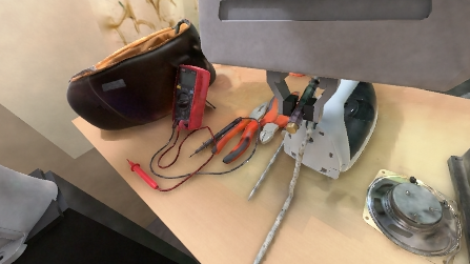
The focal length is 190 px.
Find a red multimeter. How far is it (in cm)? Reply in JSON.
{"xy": [190, 77], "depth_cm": 38.6}
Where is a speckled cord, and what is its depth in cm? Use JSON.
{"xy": [309, 130], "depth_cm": 22.1}
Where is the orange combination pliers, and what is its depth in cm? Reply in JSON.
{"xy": [220, 143], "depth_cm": 36.1}
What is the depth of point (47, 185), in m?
0.347
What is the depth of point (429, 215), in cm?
21.6
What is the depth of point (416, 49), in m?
0.111
